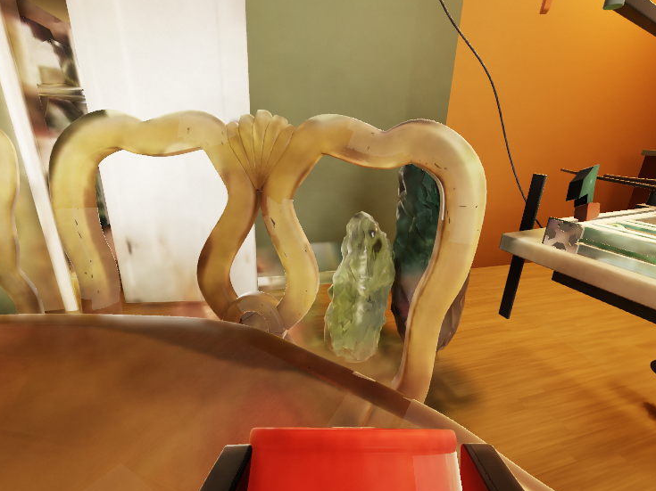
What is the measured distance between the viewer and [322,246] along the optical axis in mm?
1833

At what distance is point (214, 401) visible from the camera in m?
0.179

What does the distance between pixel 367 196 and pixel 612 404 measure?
54.80 inches

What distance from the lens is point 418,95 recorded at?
1.638 meters

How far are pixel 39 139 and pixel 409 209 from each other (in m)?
1.647

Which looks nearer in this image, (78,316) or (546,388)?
(78,316)

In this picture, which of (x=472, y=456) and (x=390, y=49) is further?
(x=390, y=49)

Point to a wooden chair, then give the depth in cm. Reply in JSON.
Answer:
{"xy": [285, 151], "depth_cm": 32.5}

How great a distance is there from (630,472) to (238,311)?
49.77 inches

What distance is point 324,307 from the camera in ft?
5.443

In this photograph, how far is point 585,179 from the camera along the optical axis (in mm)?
362

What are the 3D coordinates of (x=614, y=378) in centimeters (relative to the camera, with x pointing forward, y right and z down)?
(120.7, 118.8, 54.2)

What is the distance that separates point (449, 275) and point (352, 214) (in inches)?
60.77

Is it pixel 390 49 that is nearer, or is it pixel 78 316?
pixel 78 316

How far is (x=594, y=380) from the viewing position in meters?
1.193

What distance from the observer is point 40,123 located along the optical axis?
134.5 centimetres

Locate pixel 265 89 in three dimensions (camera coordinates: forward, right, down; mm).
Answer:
(1450, -306, -794)

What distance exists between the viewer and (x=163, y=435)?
0.160 meters
